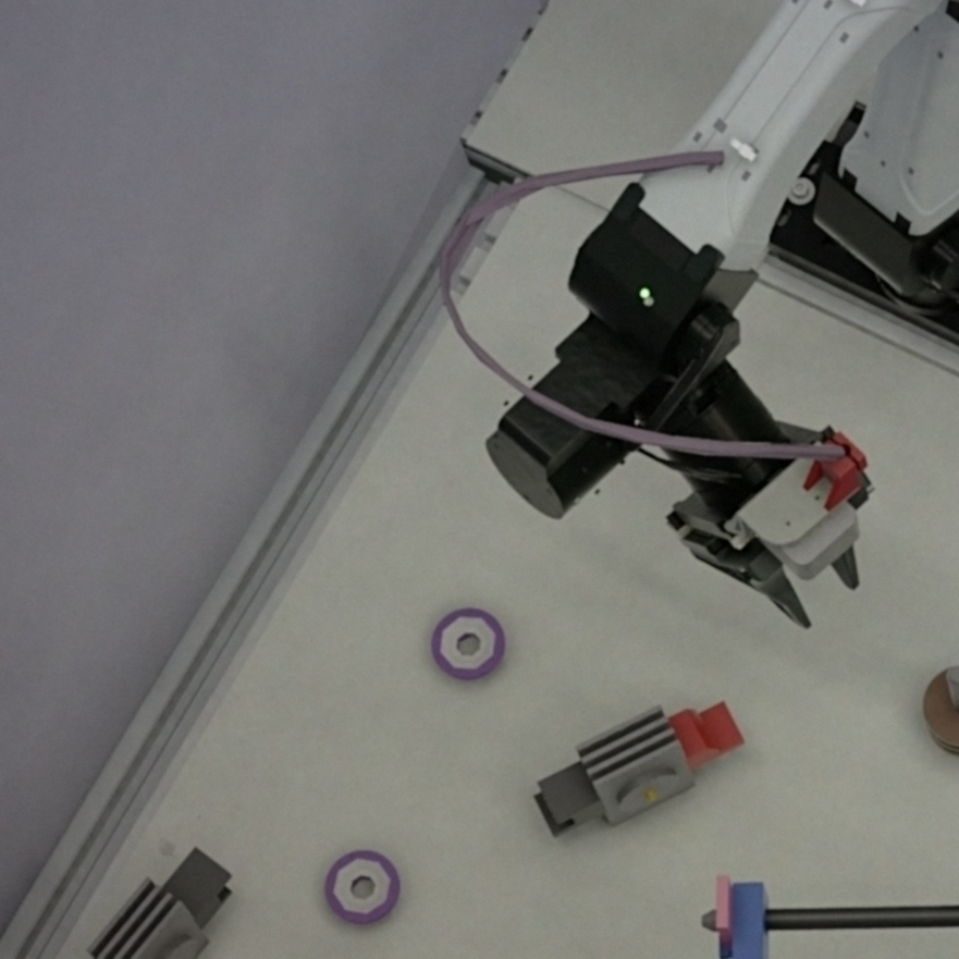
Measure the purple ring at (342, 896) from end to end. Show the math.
Real span ≈ 4.2 cm
Endpoints: (335, 914), (389, 860)
Apparent span = √((389 − 335)² + (914 − 860)²) = 76 px
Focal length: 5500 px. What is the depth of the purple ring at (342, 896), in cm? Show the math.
Depth = focal length × real span / apparent span = 5500 × 4.2 / 76 = 303.9 cm
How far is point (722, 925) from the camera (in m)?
2.824
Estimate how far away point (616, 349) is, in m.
2.819
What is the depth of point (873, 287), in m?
3.112
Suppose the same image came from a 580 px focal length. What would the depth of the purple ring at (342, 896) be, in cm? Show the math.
Depth = focal length × real span / apparent span = 580 × 4.2 / 76 = 32.1 cm
